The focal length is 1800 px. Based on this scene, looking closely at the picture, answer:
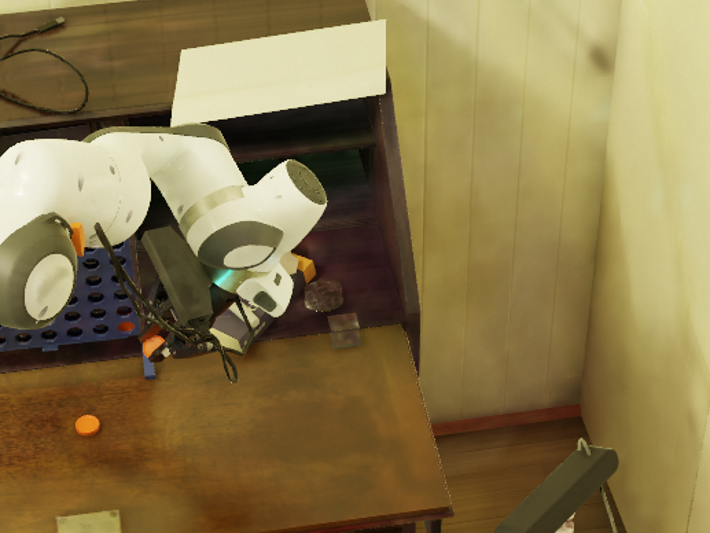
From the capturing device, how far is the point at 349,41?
2633mm

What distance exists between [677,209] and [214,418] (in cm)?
81.8

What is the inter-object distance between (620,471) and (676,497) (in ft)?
1.102

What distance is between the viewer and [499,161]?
121.60 inches

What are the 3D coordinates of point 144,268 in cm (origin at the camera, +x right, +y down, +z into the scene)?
(-30.9, 0.3, 265.0)

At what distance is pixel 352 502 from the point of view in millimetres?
2332

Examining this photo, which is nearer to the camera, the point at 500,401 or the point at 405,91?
the point at 405,91

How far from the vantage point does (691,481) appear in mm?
2869

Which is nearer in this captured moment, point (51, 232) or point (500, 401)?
point (51, 232)

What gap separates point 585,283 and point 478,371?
0.273m

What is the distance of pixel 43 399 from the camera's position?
245.5 centimetres

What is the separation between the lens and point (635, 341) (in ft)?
10.157

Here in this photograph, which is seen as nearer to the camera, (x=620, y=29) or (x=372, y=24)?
(x=372, y=24)

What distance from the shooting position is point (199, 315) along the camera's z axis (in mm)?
2172

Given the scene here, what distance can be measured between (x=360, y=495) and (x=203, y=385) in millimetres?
286

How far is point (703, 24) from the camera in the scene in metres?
2.548

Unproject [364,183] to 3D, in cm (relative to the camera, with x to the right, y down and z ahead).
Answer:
(1.5, -12.8, 278.7)
